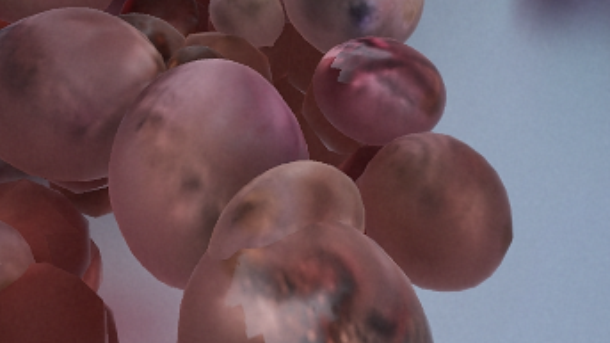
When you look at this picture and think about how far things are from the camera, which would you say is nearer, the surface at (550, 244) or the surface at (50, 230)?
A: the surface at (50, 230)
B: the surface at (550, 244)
B
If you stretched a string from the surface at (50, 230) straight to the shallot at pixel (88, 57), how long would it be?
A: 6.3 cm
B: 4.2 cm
B
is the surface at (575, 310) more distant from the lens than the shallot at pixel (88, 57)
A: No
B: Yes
A
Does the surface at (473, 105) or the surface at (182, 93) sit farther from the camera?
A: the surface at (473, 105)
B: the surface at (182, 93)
A
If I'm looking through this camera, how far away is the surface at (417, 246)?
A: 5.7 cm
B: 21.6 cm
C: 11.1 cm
C
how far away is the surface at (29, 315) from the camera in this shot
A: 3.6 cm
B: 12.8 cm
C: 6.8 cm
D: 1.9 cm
B
